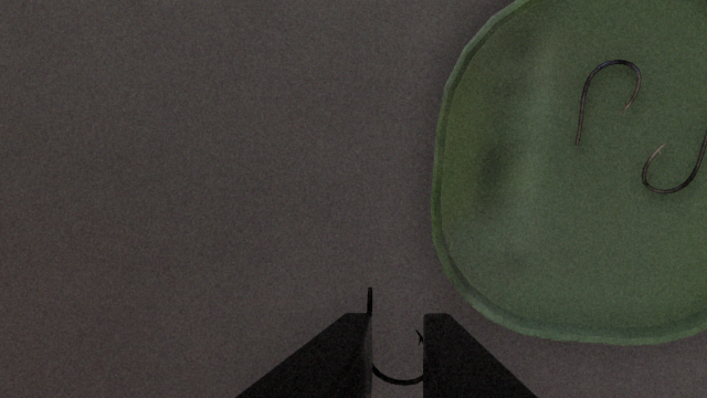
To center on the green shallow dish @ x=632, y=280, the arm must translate right.
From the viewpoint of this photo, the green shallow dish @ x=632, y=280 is 0.14 m away.
